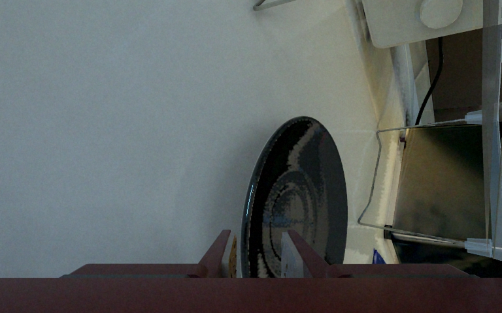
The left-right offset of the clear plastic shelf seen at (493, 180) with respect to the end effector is twenty-eight centimetres to the right.
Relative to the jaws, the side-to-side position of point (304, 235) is four centimetres to the right.
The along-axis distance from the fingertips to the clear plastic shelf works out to twenty-two centimetres.
